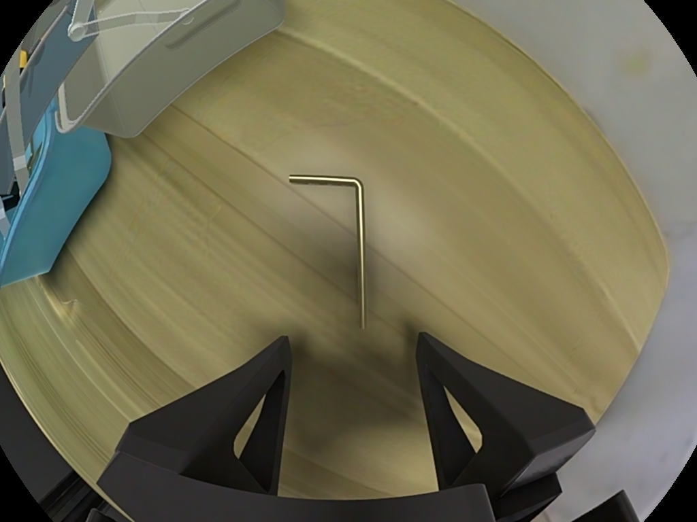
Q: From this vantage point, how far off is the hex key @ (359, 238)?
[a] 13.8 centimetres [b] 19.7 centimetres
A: a
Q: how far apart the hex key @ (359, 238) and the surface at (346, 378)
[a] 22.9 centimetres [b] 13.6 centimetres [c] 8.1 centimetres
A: c
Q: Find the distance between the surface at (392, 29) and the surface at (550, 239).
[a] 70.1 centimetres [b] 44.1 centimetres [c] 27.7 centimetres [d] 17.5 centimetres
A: d
